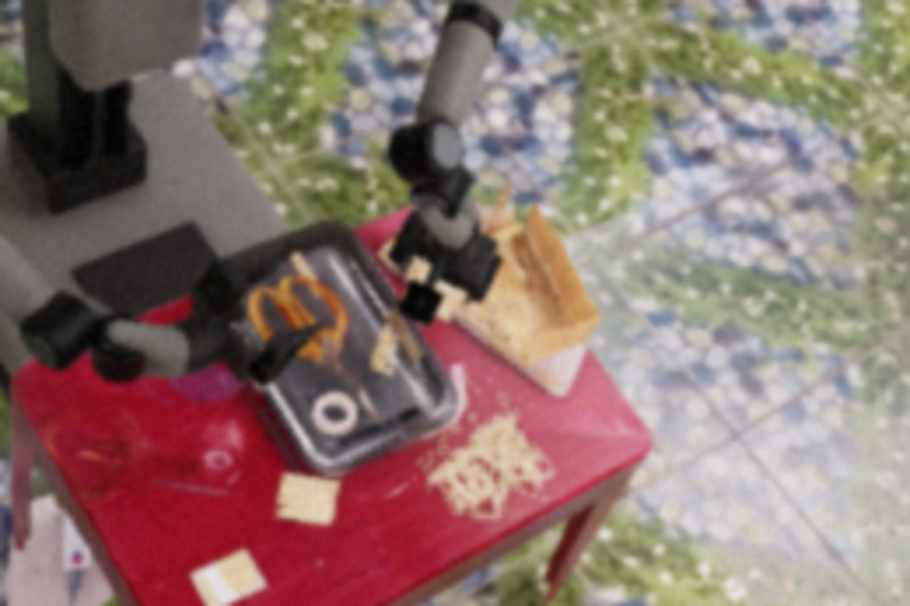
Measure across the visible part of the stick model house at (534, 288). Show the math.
Actual span ≈ 15.7 cm
Edges: (490, 346), (564, 249)
Span in the image = √((564 − 490)² + (346 − 249)²) = 122 px
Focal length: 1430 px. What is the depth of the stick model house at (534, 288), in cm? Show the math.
Distance = focal length × actual span ÷ span in the image = 1430 × 15.7 ÷ 122 = 184.0 cm
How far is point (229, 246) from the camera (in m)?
2.129
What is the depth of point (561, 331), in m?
1.739
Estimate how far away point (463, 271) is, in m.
1.663
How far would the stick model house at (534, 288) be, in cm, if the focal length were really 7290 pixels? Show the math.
Distance = focal length × actual span ÷ span in the image = 7290 × 15.7 ÷ 122 = 938.1 cm
